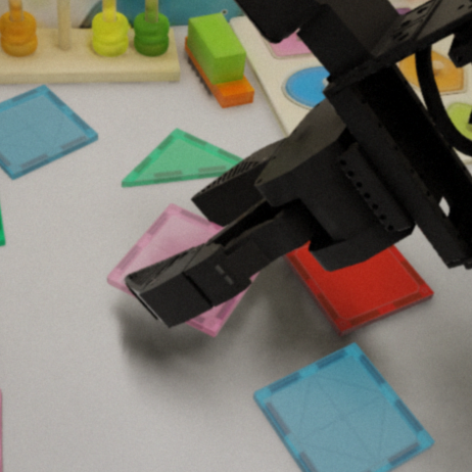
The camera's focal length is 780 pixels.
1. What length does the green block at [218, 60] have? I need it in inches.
2.6
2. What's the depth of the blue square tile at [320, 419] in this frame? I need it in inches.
17.3
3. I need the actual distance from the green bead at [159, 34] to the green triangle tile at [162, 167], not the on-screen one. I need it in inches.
5.1
